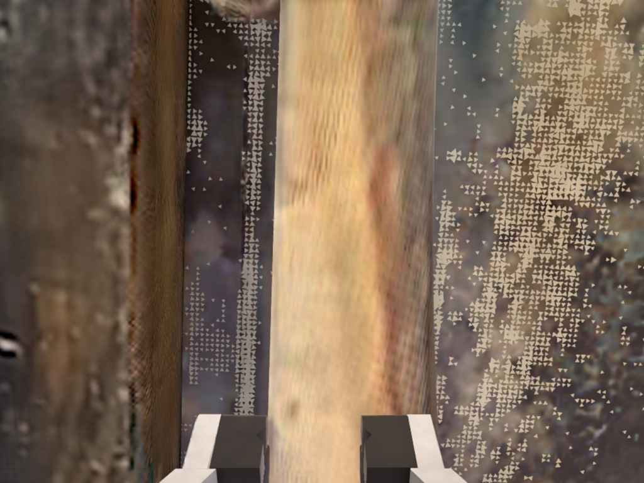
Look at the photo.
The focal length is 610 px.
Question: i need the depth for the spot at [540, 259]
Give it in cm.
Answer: approximately 24.9 cm

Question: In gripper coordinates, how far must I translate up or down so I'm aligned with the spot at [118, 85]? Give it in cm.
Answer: up by 6.0 cm

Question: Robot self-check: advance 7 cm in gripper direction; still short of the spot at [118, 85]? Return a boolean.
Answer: true

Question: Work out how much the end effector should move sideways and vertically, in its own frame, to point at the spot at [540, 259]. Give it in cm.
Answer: right by 9.1 cm and down by 1.5 cm

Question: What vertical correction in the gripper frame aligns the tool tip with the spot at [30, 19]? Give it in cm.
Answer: up by 7.9 cm

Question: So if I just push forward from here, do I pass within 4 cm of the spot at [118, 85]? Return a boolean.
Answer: false

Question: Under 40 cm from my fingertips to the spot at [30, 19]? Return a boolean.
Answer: true

